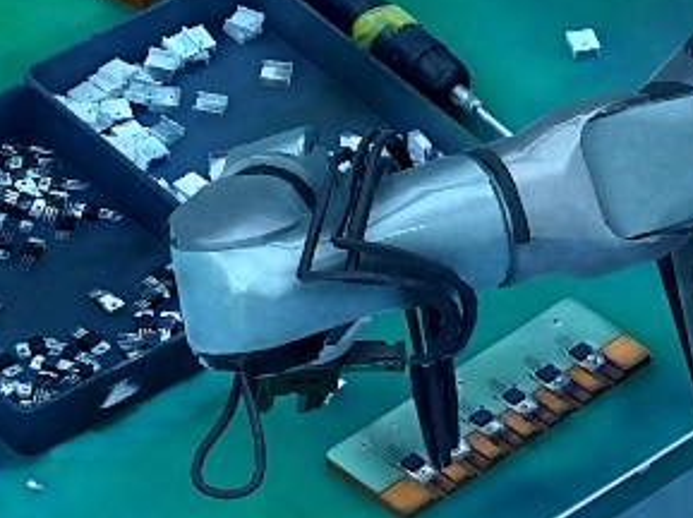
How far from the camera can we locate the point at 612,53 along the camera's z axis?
3363 mm

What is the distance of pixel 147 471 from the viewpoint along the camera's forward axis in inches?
121.95

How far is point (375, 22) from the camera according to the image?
3329mm

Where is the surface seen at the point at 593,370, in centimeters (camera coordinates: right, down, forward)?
(13.1, 5.9, 315.3)

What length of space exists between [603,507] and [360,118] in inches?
12.68

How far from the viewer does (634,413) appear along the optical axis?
10.291 feet

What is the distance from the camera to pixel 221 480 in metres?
3.093

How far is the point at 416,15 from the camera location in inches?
133.32

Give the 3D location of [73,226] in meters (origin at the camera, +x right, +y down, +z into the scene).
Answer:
(-0.148, -0.018, 3.232)

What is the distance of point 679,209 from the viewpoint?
2.777m

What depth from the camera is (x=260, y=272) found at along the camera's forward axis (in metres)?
2.703

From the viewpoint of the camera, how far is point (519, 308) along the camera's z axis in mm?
3199

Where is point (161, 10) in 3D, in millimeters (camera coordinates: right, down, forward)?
(-103, -139, 3335)
